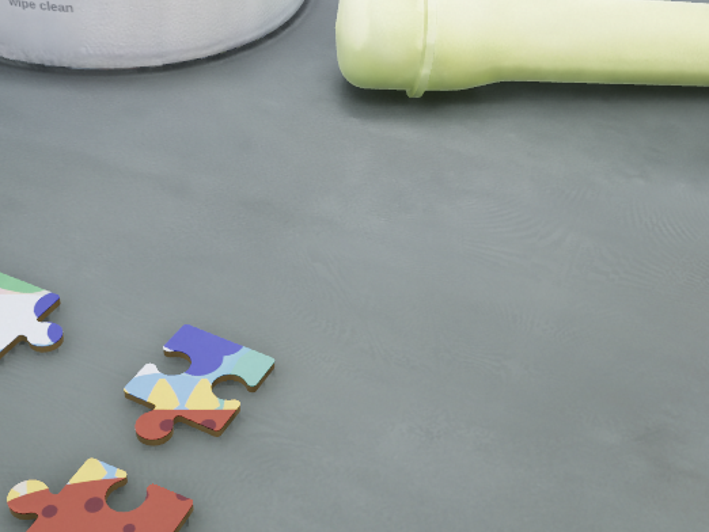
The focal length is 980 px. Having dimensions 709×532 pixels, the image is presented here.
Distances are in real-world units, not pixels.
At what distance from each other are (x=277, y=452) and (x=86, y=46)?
212 mm

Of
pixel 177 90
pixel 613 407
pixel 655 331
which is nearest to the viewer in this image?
pixel 613 407

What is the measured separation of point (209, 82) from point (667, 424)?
0.736 feet

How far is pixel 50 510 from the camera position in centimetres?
22.4

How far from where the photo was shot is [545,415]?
0.261 meters

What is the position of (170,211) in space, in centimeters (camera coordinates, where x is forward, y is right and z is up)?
(32.2, -6.1, 1.8)

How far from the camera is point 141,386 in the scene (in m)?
0.256

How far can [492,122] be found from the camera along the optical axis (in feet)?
1.239

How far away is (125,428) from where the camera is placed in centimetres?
24.9

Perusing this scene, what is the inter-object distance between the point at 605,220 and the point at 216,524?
0.173 meters

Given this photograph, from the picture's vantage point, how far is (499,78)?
37.9 centimetres

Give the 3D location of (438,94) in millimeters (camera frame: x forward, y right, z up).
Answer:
(393, 34, 69)

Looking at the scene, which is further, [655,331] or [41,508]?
[655,331]

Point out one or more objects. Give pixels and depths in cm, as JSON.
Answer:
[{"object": "yellow toy microphone", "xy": [535, 40], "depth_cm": 36.9}]

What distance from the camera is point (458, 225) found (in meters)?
0.324

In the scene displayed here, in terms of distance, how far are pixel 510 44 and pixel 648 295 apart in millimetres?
117

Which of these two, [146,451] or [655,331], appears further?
[655,331]

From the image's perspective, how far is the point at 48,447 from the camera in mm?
243
